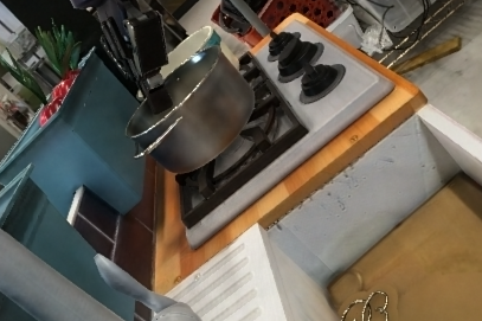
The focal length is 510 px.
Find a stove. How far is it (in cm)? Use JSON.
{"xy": [326, 95], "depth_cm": 45.4}
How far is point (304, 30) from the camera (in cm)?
61.6
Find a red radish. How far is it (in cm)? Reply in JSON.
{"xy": [63, 65], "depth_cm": 61.3}
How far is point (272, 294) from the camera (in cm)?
33.8
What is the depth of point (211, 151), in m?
0.433
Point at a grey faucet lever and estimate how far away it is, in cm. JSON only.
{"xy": [178, 318], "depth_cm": 29.0}
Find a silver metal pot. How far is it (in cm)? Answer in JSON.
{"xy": [199, 119], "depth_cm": 42.2}
